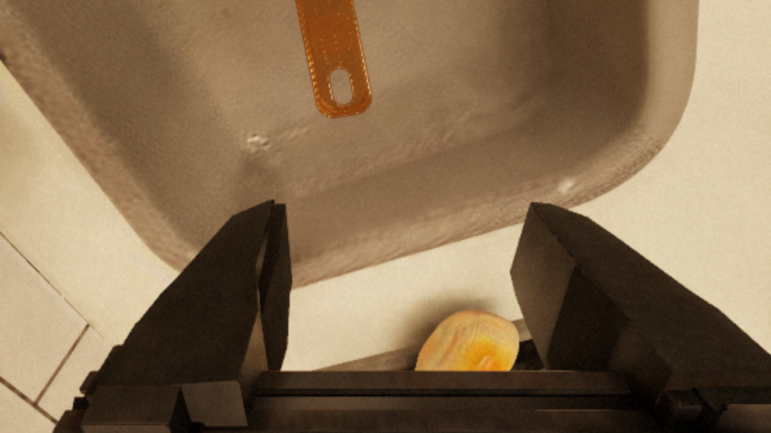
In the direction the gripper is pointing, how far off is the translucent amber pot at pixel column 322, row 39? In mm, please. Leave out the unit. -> 82
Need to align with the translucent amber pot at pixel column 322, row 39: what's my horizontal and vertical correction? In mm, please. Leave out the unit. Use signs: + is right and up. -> [-23, +32]
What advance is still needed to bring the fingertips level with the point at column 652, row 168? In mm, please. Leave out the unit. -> 45
